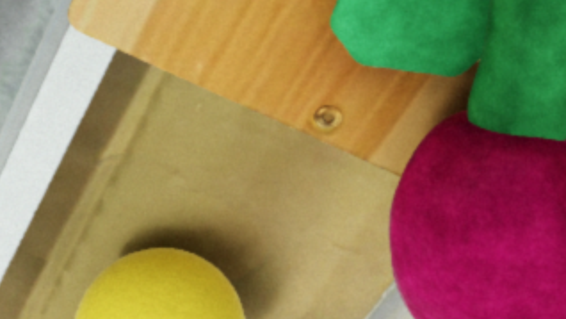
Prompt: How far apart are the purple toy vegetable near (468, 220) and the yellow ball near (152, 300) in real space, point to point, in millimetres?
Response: 169

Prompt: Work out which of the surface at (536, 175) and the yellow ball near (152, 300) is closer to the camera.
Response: surface at (536, 175)

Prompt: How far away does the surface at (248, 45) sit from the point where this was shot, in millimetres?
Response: 224

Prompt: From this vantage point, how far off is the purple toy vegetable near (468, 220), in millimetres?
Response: 207

